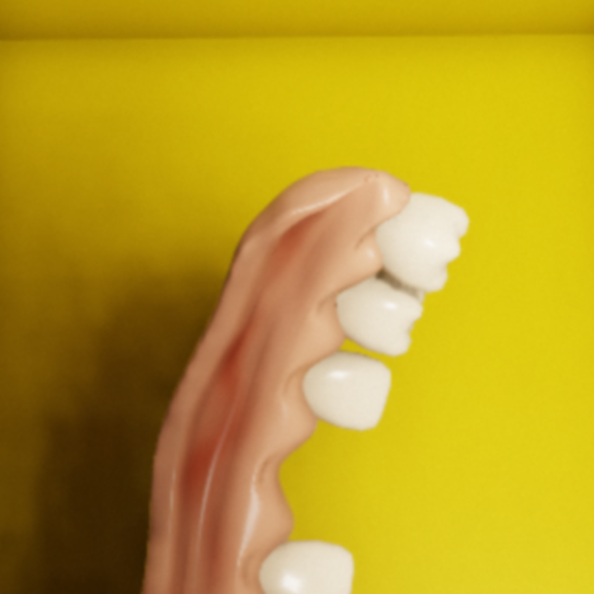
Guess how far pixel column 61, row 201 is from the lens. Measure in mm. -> 185 millimeters
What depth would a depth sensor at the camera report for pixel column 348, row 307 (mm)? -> 109 millimeters
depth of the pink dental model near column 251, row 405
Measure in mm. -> 112 millimeters
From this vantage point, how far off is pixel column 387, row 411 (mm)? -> 169 millimeters
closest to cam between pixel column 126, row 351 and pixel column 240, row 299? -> Pixel column 240, row 299
